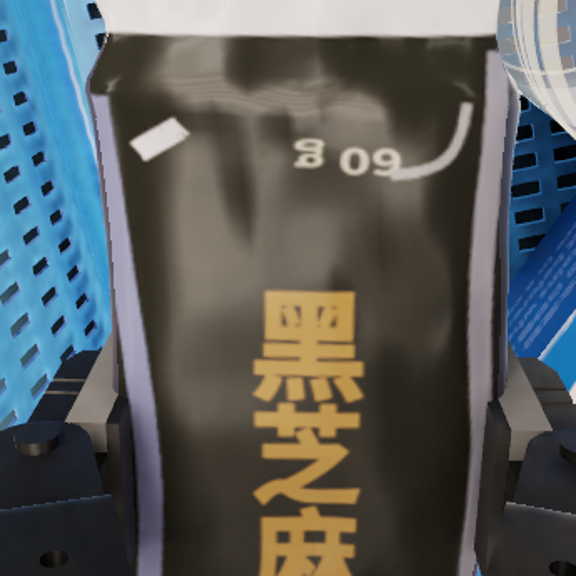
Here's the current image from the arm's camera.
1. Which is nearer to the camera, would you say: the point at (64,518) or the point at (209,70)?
the point at (64,518)
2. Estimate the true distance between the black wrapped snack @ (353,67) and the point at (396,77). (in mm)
5 mm
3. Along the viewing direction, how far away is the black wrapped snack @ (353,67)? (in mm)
111 mm
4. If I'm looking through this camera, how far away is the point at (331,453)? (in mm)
127 mm
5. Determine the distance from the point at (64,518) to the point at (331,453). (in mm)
45 mm
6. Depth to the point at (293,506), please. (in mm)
130 mm
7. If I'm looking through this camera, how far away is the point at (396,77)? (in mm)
110 mm
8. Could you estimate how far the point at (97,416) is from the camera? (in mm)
122 mm
